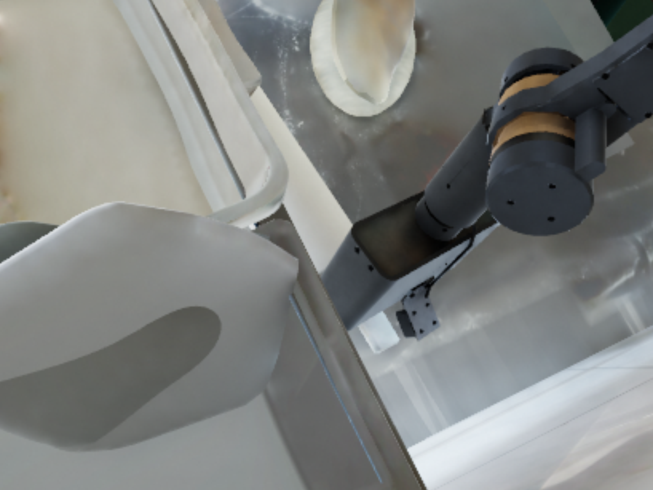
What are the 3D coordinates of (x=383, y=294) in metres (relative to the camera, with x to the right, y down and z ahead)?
(0.040, 0.034, 0.434)

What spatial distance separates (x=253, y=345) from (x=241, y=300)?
0.036m

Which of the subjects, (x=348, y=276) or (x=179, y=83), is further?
(x=348, y=276)

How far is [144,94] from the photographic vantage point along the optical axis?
1.136ft

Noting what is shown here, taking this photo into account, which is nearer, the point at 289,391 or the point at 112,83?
the point at 289,391

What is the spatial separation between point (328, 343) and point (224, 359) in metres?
0.059

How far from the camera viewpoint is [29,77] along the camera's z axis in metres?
0.345

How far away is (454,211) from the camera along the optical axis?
41.7 cm

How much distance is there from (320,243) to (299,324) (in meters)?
0.259

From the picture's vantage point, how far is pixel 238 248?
259 mm

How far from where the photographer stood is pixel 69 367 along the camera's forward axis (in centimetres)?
26.3

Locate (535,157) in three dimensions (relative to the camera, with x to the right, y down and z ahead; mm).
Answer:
(96, -40, 288)

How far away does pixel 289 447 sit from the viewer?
0.348 meters

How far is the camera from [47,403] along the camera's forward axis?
271 mm

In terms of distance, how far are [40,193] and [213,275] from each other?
136 millimetres

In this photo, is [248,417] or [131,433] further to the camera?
[248,417]

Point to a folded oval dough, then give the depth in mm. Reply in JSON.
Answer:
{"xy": [366, 8], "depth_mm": 629}

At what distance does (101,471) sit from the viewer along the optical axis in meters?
0.348
